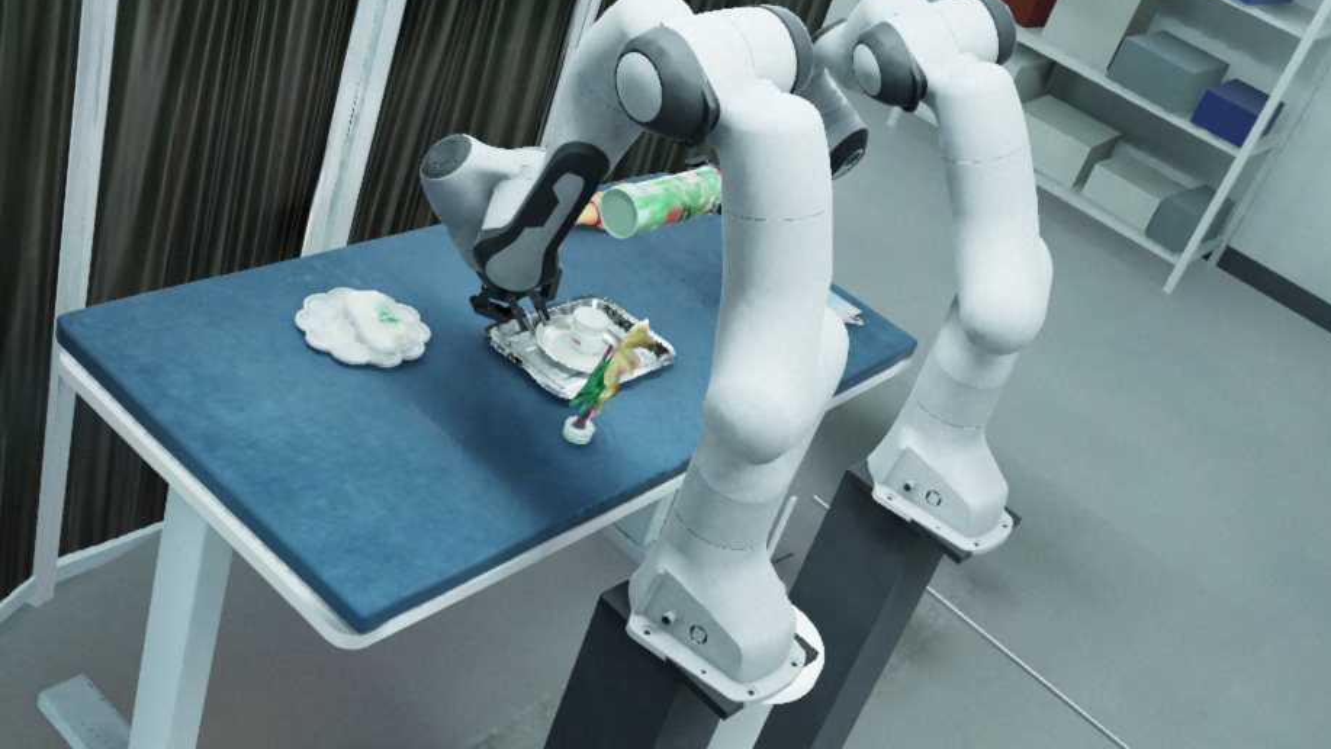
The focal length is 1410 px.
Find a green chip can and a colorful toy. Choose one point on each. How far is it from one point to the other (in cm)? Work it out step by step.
Green chip can: at (659, 201), depth ≈ 192.5 cm
Colorful toy: at (620, 363), depth ≈ 181.4 cm
Offset across the image ≈ 22.3 cm
Depth offset = 192.5 - 181.4 = 11.1 cm
Straight-line distance = sqrt(offset across the image^2 + depth offset^2) = sqrt(22.3^2 + 11.1^2) = 24.9 cm
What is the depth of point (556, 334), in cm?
204.0
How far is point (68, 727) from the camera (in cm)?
203.2
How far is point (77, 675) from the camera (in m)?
2.109
